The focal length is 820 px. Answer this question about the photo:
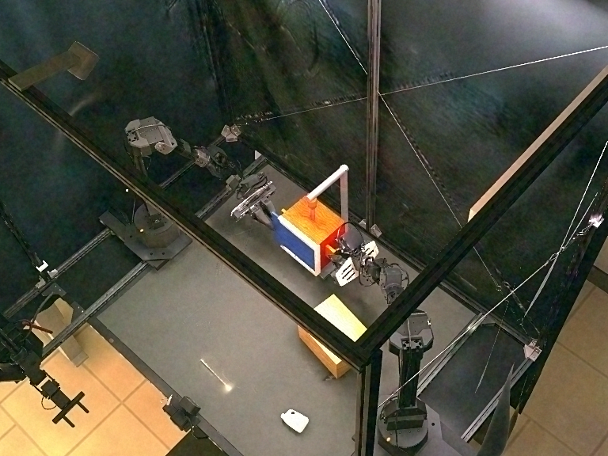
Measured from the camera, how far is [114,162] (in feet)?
3.35

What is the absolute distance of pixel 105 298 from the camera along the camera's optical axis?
7.773 ft

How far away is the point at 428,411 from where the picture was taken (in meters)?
2.12

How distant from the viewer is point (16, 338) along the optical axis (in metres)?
2.19

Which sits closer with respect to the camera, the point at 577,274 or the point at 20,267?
the point at 577,274

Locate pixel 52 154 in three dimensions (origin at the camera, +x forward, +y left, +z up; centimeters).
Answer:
(218.0, 67.2, 19.6)

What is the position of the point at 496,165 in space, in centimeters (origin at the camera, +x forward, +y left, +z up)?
(180.1, -42.6, 13.9)

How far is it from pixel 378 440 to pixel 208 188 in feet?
3.22

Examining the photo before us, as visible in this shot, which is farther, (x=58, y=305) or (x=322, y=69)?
(x=58, y=305)

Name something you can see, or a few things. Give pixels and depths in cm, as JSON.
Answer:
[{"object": "red box", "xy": [301, 218], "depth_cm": 225.5}, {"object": "white rounded chunk", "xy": [299, 425], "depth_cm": 212.3}]

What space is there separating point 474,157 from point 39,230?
1.21 m

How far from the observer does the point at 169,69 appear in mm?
2292

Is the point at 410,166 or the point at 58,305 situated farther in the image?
the point at 58,305

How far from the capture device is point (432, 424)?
2094 millimetres

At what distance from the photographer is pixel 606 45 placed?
1.37 metres

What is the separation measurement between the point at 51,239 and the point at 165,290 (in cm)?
35.6

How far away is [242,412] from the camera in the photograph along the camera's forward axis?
218.2cm

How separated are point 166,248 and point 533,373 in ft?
3.73
